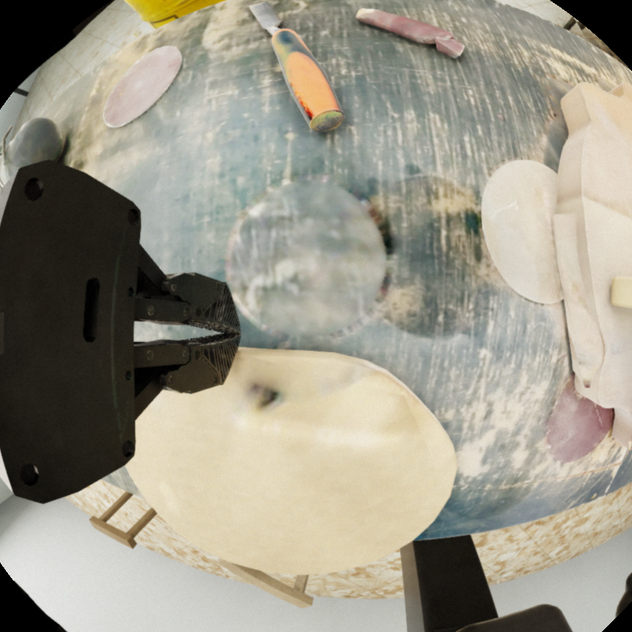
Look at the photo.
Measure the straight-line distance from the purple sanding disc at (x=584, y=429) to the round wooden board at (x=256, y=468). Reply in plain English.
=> Somewhere around 337 millimetres.
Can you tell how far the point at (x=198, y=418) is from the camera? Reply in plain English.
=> About 210 millimetres.
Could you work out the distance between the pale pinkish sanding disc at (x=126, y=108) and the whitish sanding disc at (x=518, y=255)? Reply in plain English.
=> Best guess: 435 millimetres.
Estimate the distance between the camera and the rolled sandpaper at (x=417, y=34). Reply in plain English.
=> Roughly 149 millimetres from the viewpoint.
